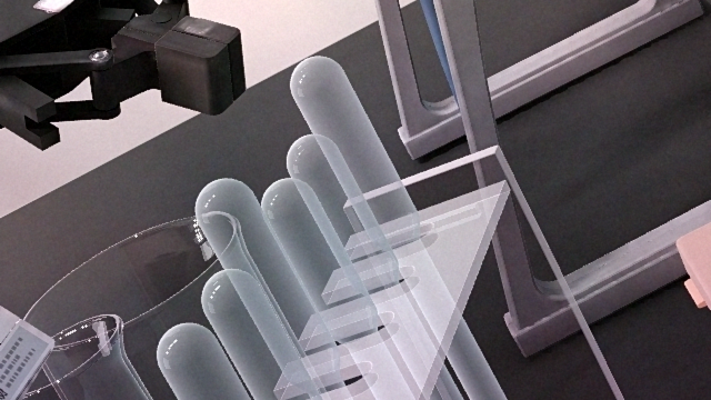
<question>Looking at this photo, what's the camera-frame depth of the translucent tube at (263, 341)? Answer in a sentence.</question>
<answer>Its depth is about 0.53m.</answer>
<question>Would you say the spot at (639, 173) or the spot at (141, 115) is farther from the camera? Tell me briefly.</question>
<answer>The spot at (141, 115).</answer>
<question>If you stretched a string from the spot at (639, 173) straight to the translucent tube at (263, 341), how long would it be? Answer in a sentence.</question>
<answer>I'd say 0.58m.</answer>
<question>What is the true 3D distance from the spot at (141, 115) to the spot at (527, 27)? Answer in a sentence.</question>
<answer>That's roughly 0.54m.</answer>
